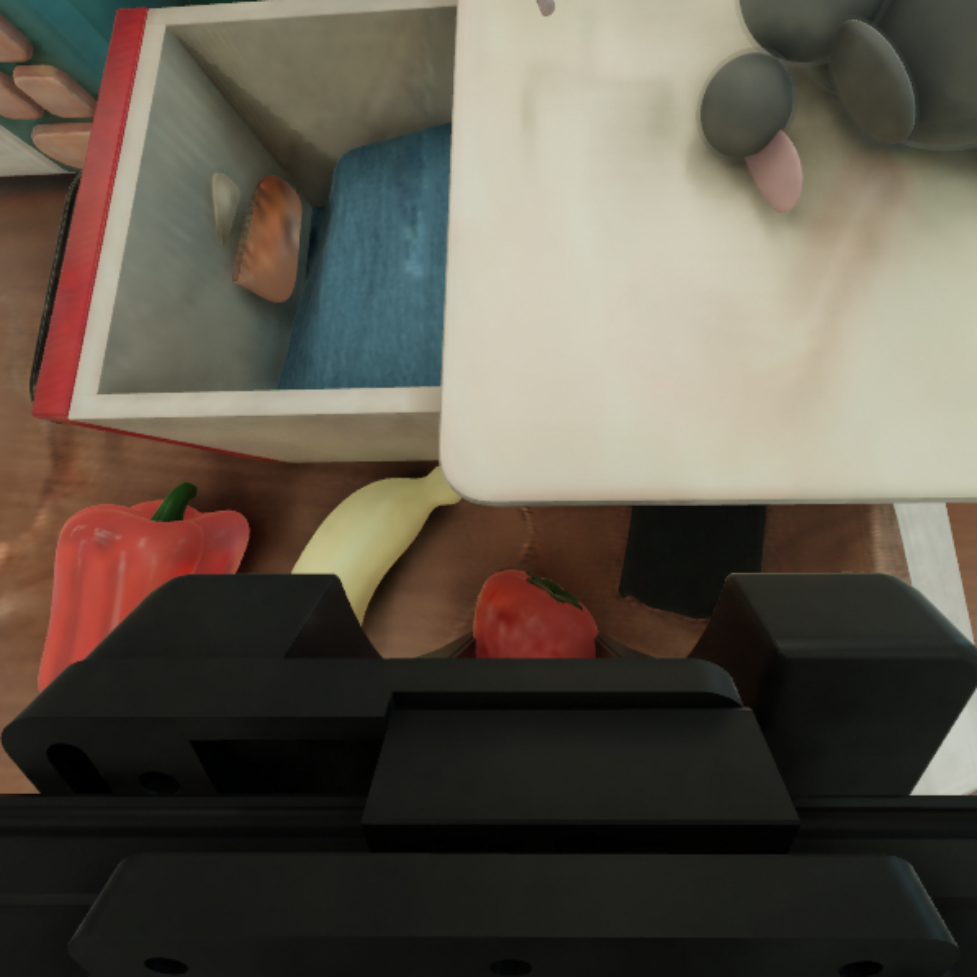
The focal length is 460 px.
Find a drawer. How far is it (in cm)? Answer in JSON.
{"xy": [238, 192], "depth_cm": 14.6}
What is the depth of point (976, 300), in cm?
7.9
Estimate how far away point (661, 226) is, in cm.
8.5
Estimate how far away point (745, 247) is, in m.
0.08
